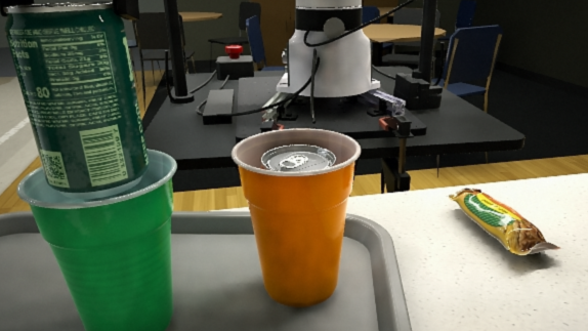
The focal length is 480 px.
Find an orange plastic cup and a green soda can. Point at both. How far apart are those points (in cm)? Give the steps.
Orange plastic cup: at (303, 225), depth ≈ 32.6 cm
Green soda can: at (71, 47), depth ≈ 23.9 cm
Gap in the image plane ≈ 14.9 cm
Depth gap = 32.6 - 23.9 = 8.7 cm
Straight-line distance = sqrt(gap in the image plane^2 + depth gap^2) = sqrt(14.9^2 + 8.7^2) = 17.3 cm
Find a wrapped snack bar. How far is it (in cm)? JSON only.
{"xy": [496, 223], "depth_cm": 44.2}
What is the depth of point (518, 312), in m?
0.362
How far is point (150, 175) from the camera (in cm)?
34.5
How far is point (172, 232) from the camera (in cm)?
46.9
